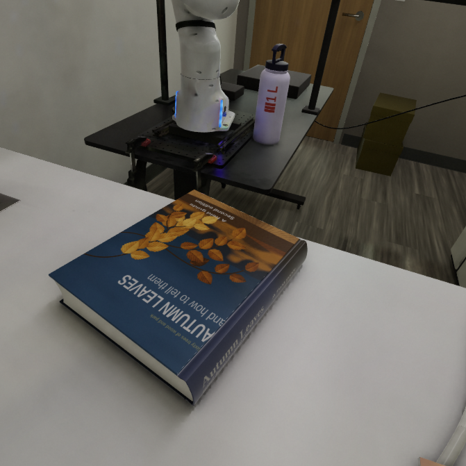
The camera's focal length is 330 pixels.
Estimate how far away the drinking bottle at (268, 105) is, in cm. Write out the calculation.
Real size ≈ 8.5 cm
Edge pixels: (257, 104), (284, 108)
Size in pixels = √((284 − 257)² + (108 − 104)²) = 27 px
Depth = focal length × real size ÷ size in pixels = 330 × 8.5 ÷ 27 = 103.9 cm
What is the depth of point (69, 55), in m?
1.39
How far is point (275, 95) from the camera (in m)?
0.96
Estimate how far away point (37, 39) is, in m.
1.24
